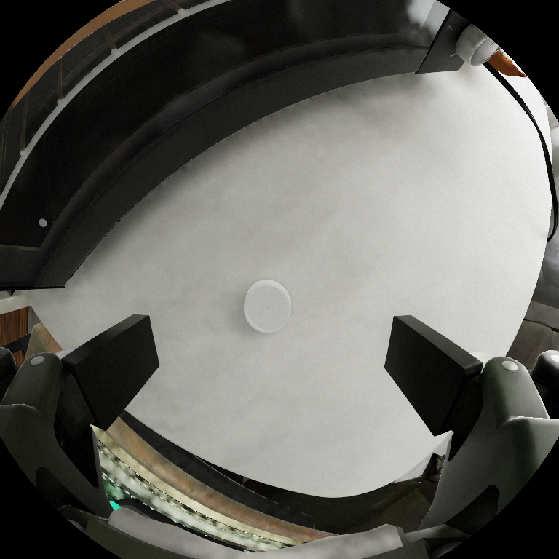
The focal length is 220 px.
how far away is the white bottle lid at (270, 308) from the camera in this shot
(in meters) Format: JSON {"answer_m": 0.116}
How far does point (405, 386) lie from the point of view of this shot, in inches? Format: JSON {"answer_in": 2.2}
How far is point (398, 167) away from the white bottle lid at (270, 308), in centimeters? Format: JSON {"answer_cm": 11.8}
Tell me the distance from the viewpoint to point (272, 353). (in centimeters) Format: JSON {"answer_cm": 12.8}
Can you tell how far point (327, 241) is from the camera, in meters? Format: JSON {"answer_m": 0.120}
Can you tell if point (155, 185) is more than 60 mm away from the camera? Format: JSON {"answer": true}
